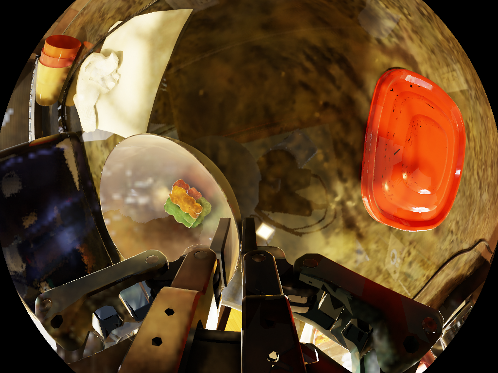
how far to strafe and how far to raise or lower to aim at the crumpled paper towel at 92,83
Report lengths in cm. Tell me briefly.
Adjust 18 centimetres to the left and 14 centimetres up.
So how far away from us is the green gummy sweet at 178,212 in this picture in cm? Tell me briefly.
About 14 centimetres from the camera.
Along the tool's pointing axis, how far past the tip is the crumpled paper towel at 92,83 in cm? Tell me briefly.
Estimated 6 centimetres.
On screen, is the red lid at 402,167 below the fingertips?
No.
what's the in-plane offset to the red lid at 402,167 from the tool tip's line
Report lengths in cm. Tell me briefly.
Translate 14 centimetres to the right and 4 centimetres up.
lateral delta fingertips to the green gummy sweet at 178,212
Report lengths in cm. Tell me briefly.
My estimate is 5 centimetres to the left.
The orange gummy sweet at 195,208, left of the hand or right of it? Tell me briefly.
Confirmed: left.
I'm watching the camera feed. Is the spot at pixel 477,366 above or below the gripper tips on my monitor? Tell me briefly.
The spot at pixel 477,366 appears below the gripper tips in the photo.
